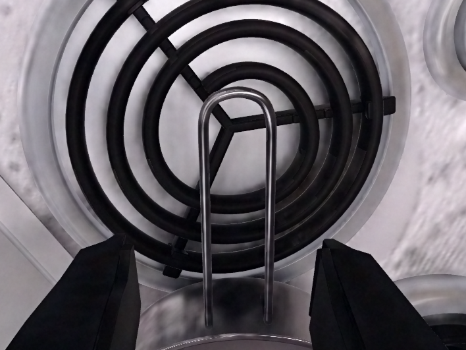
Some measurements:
1. From the tips of the fingers, how far forward along the approach axis is the silver metal pan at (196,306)?
1.8 centimeters.
2. Determine whether the gripper is lined up with the surface at (22,32) to a tolerance of 4.2 centimeters.
(a) No
(b) Yes
a
3. In which direction and by how much should the end effector translate sideways to align with the silver metal pan?
0.8 centimeters left.
4. What is the two-direction offset between the gripper axis and the surface at (123,16)?
(a) 2.8 centimeters left; 5.0 centimeters up
(b) 2.8 centimeters left; 5.0 centimeters down
(c) 2.8 centimeters right; 5.0 centimeters up
(d) 2.8 centimeters right; 5.0 centimeters down
a
5. Which vertical adjustment, up or down in the camera picture, aims the jaws straight at the silver metal pan?
(a) up
(b) down
b
6. How far must I push the gripper forward so the fingertips line up with the surface at (22,32)?
(a) 13.0 centimeters
(b) 5.9 centimeters
b
7. depth of the surface at (123,16)
(a) 20.4 centimeters
(b) 11.8 centimeters
(c) 35.4 centimeters
(d) 6.8 centimeters
b
